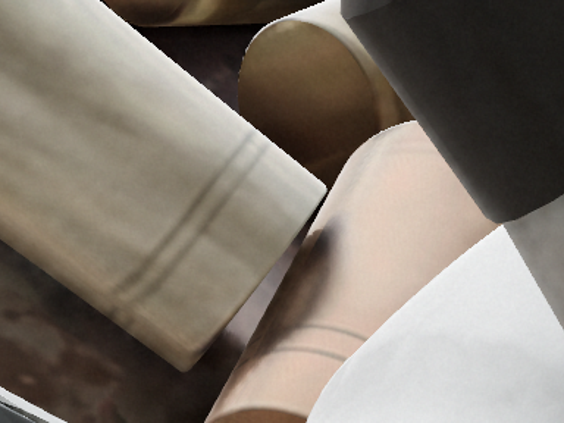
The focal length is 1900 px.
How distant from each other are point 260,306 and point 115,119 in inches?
3.60

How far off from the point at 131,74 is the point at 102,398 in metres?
0.08

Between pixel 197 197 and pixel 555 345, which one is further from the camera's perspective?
pixel 197 197

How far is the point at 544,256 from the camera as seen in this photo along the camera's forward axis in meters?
0.23

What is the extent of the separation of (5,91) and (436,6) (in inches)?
9.89

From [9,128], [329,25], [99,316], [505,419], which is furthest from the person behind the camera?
[329,25]

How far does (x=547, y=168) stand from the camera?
0.696 ft

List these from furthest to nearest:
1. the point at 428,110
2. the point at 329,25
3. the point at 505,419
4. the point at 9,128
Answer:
the point at 329,25, the point at 9,128, the point at 505,419, the point at 428,110

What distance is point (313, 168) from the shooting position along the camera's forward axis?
0.55 meters

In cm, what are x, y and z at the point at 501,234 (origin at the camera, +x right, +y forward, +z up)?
(3.7, 32.4, -0.4)

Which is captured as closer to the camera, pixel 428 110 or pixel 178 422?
pixel 428 110

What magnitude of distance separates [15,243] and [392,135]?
0.361 ft

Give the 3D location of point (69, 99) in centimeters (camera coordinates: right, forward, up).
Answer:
(-5.0, 44.6, 2.6)

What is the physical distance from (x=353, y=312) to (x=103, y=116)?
2.94 inches

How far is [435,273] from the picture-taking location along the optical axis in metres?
0.47

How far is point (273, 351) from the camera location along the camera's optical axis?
444 millimetres

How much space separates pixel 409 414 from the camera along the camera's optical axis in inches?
11.07

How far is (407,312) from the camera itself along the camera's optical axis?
1.016 feet

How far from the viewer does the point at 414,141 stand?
50.6 centimetres

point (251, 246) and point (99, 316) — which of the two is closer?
point (251, 246)

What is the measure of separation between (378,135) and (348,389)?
22.6cm

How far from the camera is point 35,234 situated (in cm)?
45.6

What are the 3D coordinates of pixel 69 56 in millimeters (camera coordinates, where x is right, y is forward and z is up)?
(-50, 449, 37)
